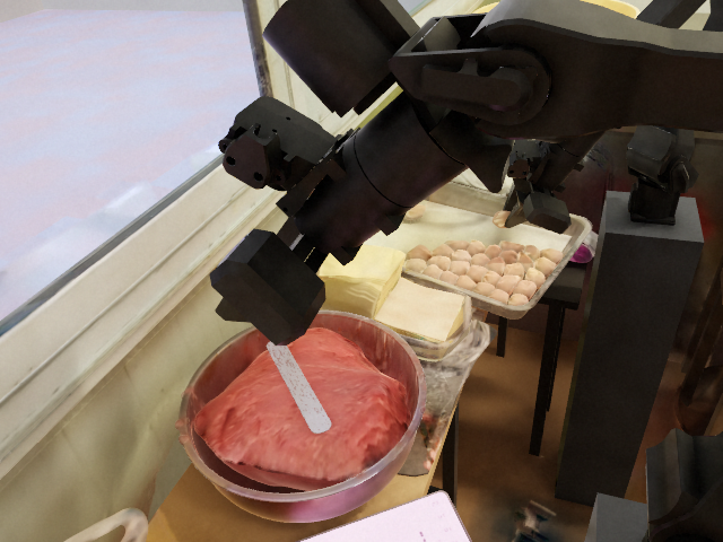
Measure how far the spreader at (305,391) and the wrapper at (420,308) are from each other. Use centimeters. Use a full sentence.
As the crow flies, the spreader at (305,391) to the wrapper at (420,308) is 24 centimetres.
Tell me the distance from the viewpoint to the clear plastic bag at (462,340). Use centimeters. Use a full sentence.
The clear plastic bag at (462,340) is at a depth of 73 centimetres.
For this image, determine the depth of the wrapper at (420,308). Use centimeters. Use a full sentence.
The z-distance from the camera to the wrapper at (420,308) is 75 centimetres.
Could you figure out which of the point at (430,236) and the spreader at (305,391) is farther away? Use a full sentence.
For the point at (430,236) versus the spreader at (305,391), the deeper object is the point at (430,236).
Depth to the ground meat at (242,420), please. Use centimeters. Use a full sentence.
The ground meat at (242,420) is at a depth of 56 centimetres.
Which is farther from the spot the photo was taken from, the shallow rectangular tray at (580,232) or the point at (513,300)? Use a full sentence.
Of the shallow rectangular tray at (580,232) and the point at (513,300), the more remote from the camera is the shallow rectangular tray at (580,232).
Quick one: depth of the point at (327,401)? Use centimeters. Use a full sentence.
The estimated depth of the point at (327,401) from the camera is 55 centimetres.
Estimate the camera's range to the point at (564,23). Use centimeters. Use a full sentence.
The depth at the point at (564,23) is 26 centimetres.
